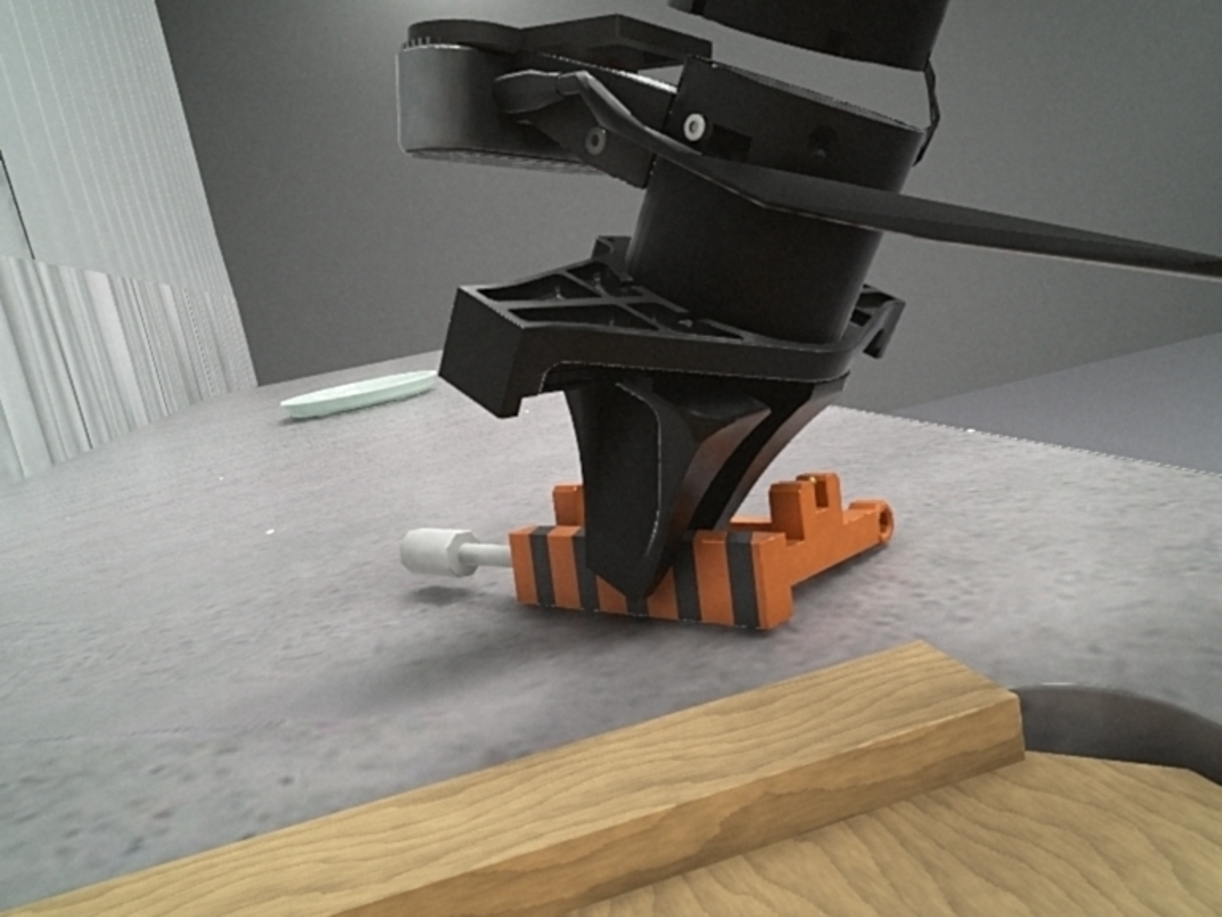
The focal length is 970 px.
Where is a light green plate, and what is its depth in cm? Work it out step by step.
Location: (315, 401)
Edge pixels: (285, 410), (434, 380)
Span in pixels = sqrt((434 - 285)**2 + (410 - 380)**2) = 152 px
True span ~ 17.7 cm
Depth = focal length * true span / span in pixels = 970 * 17.7 / 152 = 113.0 cm
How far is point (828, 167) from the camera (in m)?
0.201
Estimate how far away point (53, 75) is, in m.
1.645
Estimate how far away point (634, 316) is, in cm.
20.3
